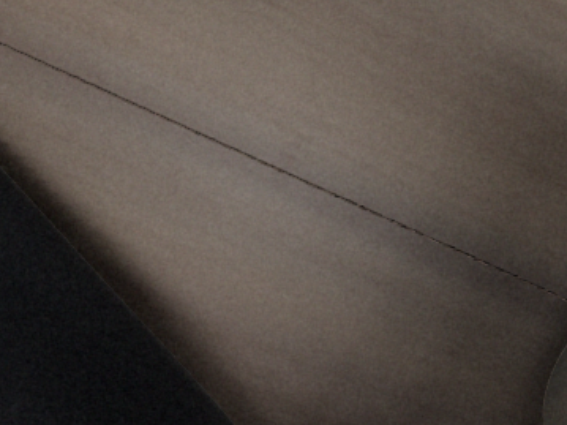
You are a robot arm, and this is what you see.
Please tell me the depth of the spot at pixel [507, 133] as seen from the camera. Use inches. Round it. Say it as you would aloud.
Eight inches.
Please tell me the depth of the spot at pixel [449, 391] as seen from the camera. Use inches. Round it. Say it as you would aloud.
Nine inches.
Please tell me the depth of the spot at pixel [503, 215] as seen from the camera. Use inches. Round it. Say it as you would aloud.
Eight inches.
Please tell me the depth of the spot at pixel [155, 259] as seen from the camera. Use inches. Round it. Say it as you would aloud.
Eight inches.
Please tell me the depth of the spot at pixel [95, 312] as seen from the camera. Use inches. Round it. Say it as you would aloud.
Six inches.
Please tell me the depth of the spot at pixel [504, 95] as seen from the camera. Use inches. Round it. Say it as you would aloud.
Eight inches.
